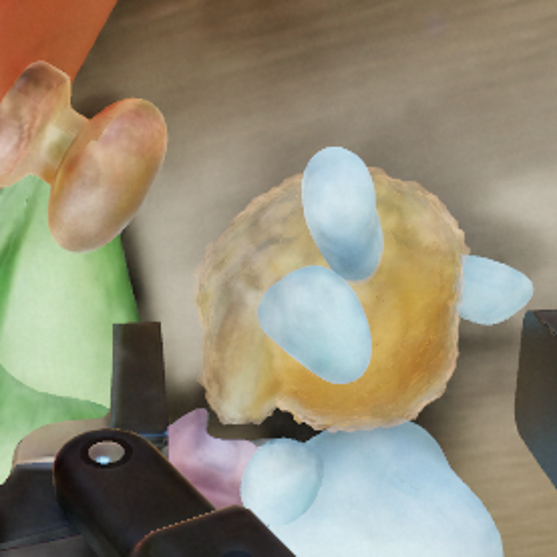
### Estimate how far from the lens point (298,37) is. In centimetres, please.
Approximately 18.5 centimetres

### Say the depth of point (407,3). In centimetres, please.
Approximately 18.0 centimetres

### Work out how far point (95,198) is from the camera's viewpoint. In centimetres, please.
Approximately 13.6 centimetres

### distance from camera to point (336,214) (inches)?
Approximately 5.7 inches

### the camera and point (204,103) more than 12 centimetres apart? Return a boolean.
True

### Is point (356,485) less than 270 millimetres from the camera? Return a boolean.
True

